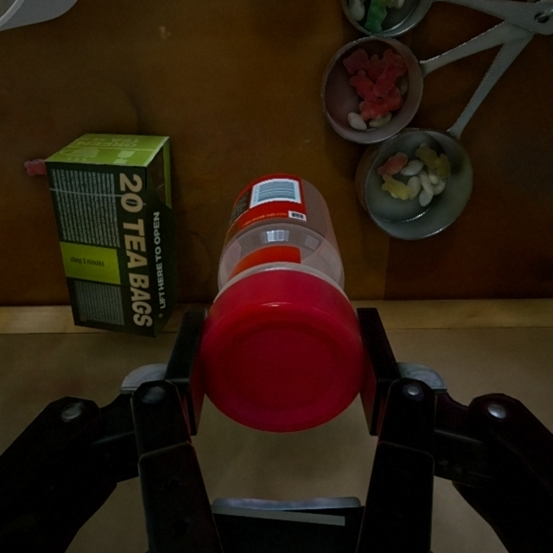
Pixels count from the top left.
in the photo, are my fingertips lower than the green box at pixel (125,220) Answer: yes
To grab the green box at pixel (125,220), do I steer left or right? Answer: left
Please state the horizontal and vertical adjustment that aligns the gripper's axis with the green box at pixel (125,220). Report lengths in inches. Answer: left: 4in / down: 1in
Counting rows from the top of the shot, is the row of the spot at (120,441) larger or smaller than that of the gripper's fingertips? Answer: larger
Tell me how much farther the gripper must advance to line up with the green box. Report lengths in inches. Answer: 6in
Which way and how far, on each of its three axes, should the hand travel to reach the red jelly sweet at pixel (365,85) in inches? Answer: right: 3in / up: 2in / forward: 9in
